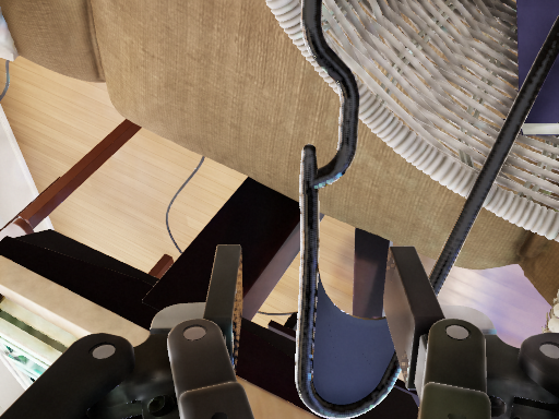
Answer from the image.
<question>Determine whether the gray wicker basket located at column 448, row 166 or the point at column 369, row 259 is closer to the camera.</question>
<answer>the gray wicker basket located at column 448, row 166</answer>
<question>How far is the point at column 8, row 283 from me, looking through this camera?</question>
<answer>68.7 centimeters</answer>
<question>Camera distance of the black hanger located at column 344, row 355?</question>
<answer>23.5 centimeters</answer>
<question>Compare the point at column 360, row 309 with the point at column 375, row 139: which one is closer to the camera?</question>
<answer>the point at column 375, row 139</answer>
<question>How far away does the point at column 181, row 128 sit from the point where this was shot?</question>
<answer>72.3 centimeters</answer>
<question>Of the point at column 27, row 61 and the point at column 451, row 262, which lies nearer to the camera?</question>
<answer>the point at column 451, row 262</answer>
<question>Using depth, how far is the gray wicker basket located at column 448, row 166 from the black hanger located at column 344, row 355?</question>
<answer>8.5 centimeters</answer>
